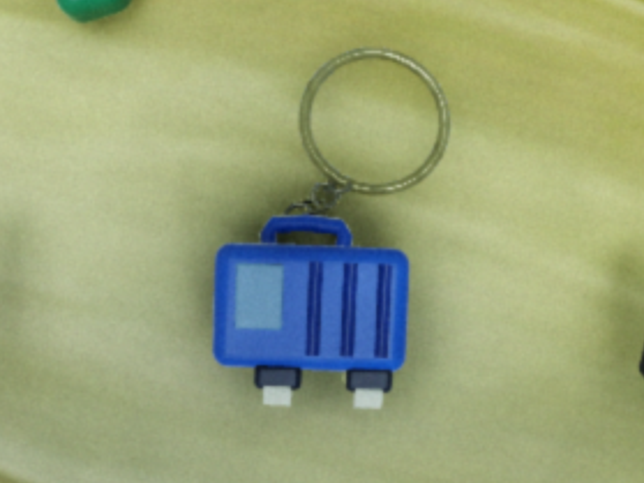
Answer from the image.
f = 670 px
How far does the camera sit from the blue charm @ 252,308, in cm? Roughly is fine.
10

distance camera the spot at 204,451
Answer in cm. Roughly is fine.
10

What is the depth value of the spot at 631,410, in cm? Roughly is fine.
11

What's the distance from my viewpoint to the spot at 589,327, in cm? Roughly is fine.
11

